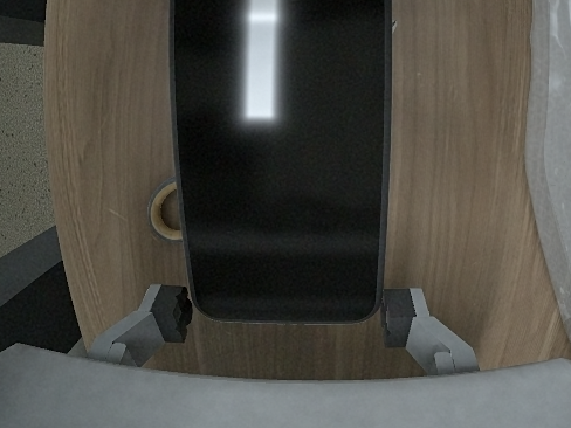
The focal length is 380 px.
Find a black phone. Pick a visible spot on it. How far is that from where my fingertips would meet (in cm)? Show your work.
Where the fingertips would meet: at (283, 298), depth ~ 14.7 cm
Black phone: at (261, 139), depth ~ 12.3 cm
Ahead = object depth - fingertip depth = 12.3 - 14.7 = -2.4 cm
Right of the fingertips ~ -0.5 cm
Down from the fingertips ~ -5.9 cm
Total distance = sqrt(ahead**2 + right**2 + down**2) = sqrt((-2.4)**2 + (-0.5)**2 + (-5.9)**2) = 6.4 cm
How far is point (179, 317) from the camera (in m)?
0.133
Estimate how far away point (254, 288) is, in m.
0.139
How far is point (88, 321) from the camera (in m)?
0.260
